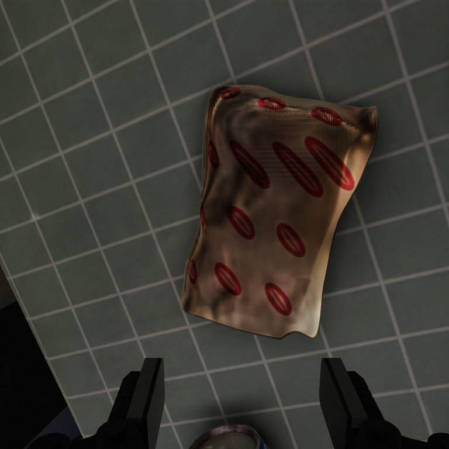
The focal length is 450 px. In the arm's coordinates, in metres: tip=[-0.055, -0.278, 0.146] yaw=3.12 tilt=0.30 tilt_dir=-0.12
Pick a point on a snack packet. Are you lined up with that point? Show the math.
Snack packet: pixel (253, 219)
Going straight down, the gripper lands at: (285, 288)
Gap right in the picture ≈ -0.020 m
Gap up in the picture ≈ 0.042 m
Picture right, in the arm's axes = (cos(yaw), sin(yaw)) = (cos(3.12), sin(3.12)) = (-1.000, 0.022)
Picture up, in the arm's axes = (-sin(yaw), cos(yaw)) = (-0.022, -1.000)
Move = gap right × picture right + gap up × picture up = -0.020 × (-1.000, 0.022) + 0.042 × (-0.022, -1.000) = (0.019, -0.042) m
New position = tip + move = (-0.055, -0.278) + (0.019, -0.042) = (-0.036, -0.320) m
Distance to move = √(0.019² + (-0.042)²) = 0.046 m
Lined up (within 0.02 m)? 0.046 ≥ 0.02, so no
